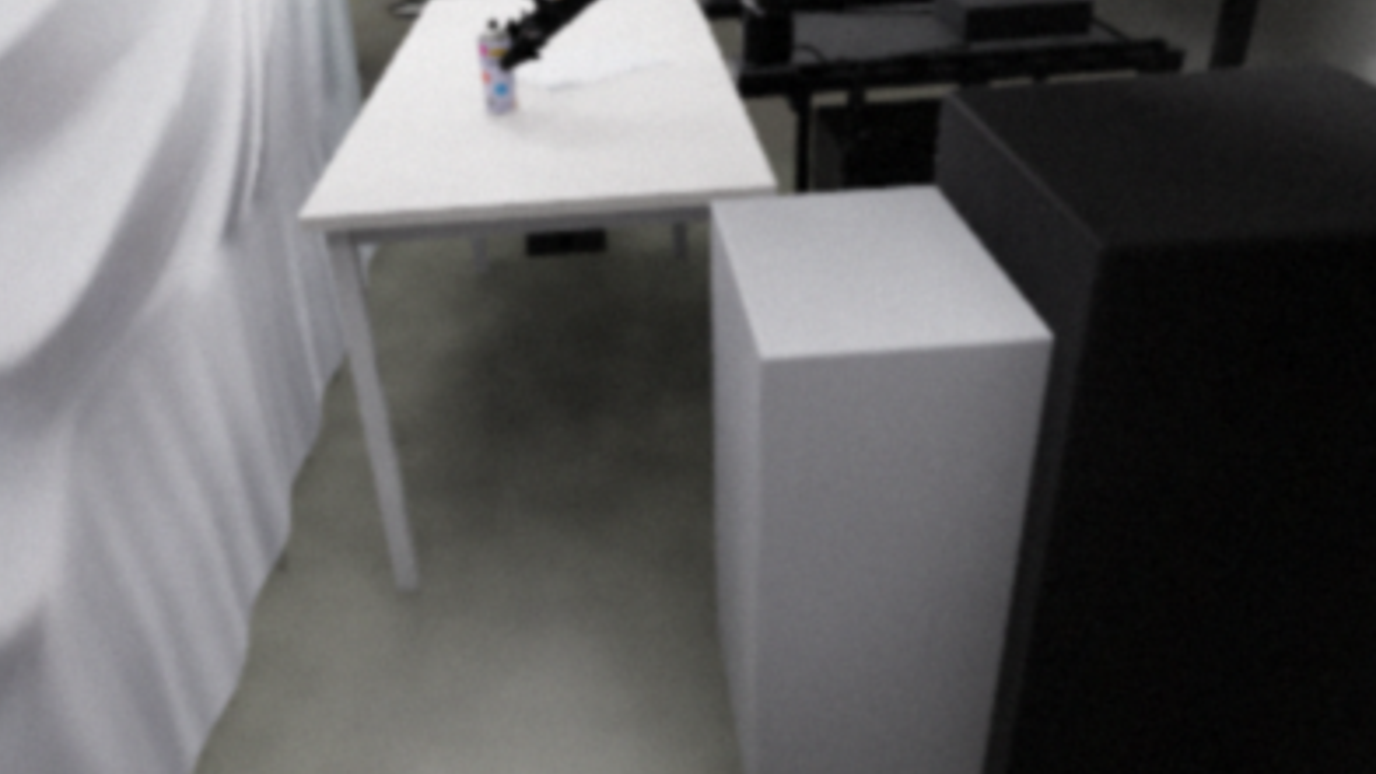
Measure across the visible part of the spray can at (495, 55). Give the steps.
True size ≈ 16.5 cm
Endpoints: (490, 17), (503, 114)
Size in the image = sqrt((503 - 490)^2 + (114 - 17)^2) = 98 px
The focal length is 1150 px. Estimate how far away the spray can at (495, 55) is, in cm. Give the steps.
Depth = focal length * true size / size in the image = 1150 * 16.5 / 98 = 193.6 cm
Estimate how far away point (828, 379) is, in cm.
123.8
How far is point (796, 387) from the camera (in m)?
1.24
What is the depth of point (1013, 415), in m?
1.27
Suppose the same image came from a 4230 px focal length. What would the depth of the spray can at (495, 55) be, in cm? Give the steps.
Depth = focal length * true size / size in the image = 4230 * 16.5 / 98 = 712.2 cm
